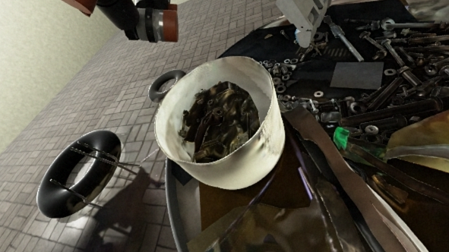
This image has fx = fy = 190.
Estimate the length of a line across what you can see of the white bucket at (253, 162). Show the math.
Real size ≈ 17.3 cm
Edge pixels: (203, 63), (233, 189)
Apparent size = √((233 − 203)² + (189 − 63)²) = 130 px
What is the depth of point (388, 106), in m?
0.233
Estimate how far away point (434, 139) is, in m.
0.185
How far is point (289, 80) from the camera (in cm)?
33.4
